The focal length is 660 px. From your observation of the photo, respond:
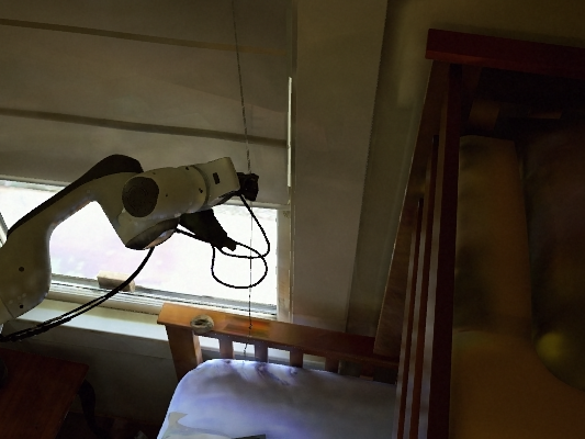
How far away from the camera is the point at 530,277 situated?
0.822m

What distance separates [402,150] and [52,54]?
0.707 meters

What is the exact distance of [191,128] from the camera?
53.87 inches

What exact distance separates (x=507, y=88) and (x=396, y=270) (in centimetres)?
50.6

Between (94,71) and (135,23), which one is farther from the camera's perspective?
(94,71)

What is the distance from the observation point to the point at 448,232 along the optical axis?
782mm

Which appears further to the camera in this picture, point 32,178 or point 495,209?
point 32,178

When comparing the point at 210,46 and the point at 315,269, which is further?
the point at 315,269

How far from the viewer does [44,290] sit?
111.7 centimetres

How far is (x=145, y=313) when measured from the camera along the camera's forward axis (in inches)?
79.26

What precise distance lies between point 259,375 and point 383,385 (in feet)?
1.087

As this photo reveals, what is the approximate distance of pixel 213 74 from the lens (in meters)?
1.247

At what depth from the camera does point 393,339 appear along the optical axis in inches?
63.38

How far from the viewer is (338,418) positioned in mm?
1673

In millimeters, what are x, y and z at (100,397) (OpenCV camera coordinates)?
(-697, 648, 2413)

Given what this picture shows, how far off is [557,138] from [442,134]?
167 millimetres

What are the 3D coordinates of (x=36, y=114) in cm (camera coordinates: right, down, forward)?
(-53.8, -22.1, 140.4)

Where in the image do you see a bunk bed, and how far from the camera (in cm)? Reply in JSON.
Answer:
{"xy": [477, 92], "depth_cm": 106.0}
